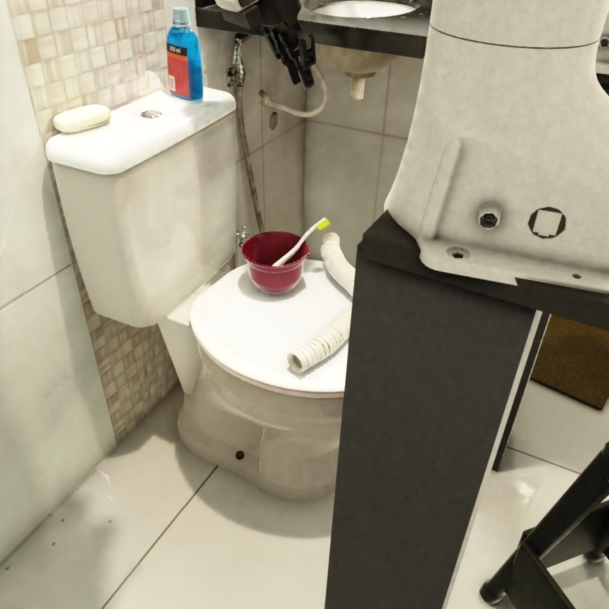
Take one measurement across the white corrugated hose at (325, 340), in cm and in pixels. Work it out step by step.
Real span ≈ 4.2 cm
Edges: (318, 332), (334, 351)
Span in the image = sqrt((334 - 318)^2 + (351 - 332)^2) = 25 px
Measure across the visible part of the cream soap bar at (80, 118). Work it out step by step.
Real span ≈ 9.5 cm
Edges: (54, 125), (110, 111)
Span in the image = sqrt((110 - 54)^2 + (125 - 111)^2) = 58 px
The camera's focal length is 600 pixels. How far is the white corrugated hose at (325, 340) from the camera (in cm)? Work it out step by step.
Distance from the camera = focal length * real span / span in the image = 600 * 4.2 / 25 = 100.8 cm
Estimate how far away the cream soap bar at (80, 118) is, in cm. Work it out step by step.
Distance from the camera = focal length * real span / span in the image = 600 * 9.5 / 58 = 98.3 cm
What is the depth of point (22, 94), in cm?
92.5
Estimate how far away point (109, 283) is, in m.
1.091
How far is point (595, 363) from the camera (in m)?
1.646
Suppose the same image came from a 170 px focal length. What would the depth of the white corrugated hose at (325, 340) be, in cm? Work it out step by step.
Distance from the camera = focal length * real span / span in the image = 170 * 4.2 / 25 = 28.6 cm
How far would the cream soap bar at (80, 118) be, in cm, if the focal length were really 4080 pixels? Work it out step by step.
Distance from the camera = focal length * real span / span in the image = 4080 * 9.5 / 58 = 668.3 cm
